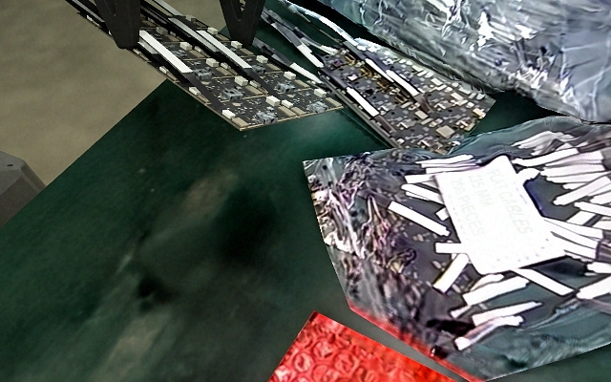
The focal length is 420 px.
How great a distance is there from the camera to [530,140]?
0.288 m

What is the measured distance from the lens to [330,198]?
0.265m

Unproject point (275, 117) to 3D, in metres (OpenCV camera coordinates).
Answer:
(-0.013, -0.031, 0.177)

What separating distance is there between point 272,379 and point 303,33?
0.298 meters

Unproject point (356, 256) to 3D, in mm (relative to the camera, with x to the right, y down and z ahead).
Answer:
(30, 38, 243)

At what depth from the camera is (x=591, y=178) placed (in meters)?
0.260

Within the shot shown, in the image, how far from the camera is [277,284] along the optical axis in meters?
0.242

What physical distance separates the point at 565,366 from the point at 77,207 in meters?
0.303

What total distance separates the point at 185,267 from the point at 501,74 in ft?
0.838

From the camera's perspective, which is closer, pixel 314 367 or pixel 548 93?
pixel 314 367

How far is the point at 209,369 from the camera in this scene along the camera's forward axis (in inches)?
8.47

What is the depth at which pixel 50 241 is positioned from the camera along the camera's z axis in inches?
10.66

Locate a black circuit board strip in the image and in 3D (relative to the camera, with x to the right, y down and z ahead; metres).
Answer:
(156, 48), at (-0.068, -0.065, 0.190)

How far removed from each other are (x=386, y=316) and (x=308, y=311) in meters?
0.042

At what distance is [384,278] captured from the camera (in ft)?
0.771

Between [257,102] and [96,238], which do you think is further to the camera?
[96,238]

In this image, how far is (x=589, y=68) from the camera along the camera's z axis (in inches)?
10.90

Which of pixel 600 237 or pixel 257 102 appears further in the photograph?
pixel 600 237
